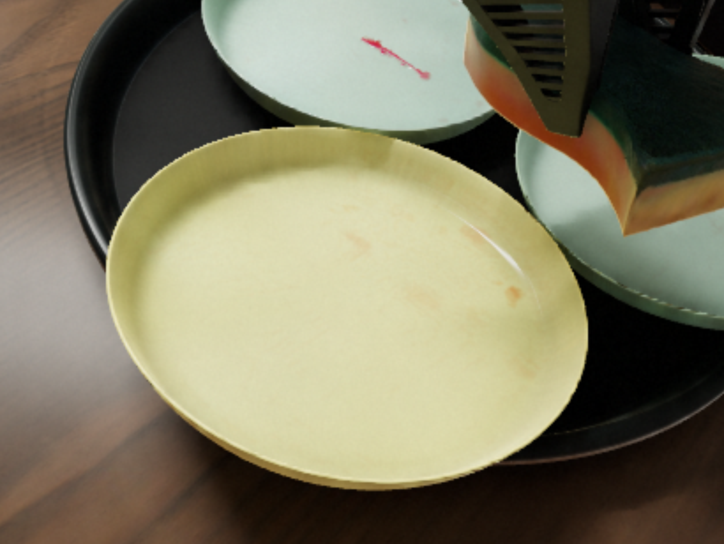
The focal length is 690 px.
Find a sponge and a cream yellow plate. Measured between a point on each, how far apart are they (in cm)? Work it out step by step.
Sponge: at (682, 136), depth: about 21.8 cm
Cream yellow plate: at (265, 269), depth: about 28.1 cm
Gap across the image: about 14.9 cm
Depth gap = 28.1 - 21.8 = 6.3 cm
Total distance = sqrt(gap across the image^2 + depth gap^2) = sqrt(14.9^2 + 6.3^2) = 16.2 cm
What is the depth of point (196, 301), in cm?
26.1
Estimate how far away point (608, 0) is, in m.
0.20
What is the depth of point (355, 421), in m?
0.24
